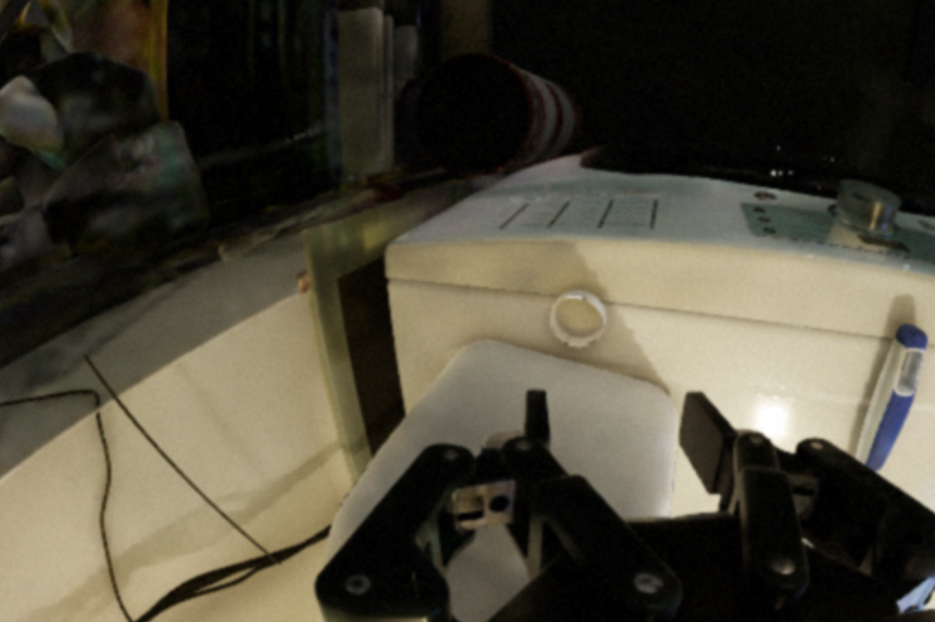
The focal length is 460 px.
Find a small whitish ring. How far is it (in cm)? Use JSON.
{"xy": [569, 310], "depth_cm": 28.1}
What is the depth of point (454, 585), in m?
0.142
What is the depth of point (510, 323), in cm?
29.7
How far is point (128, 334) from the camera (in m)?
0.280
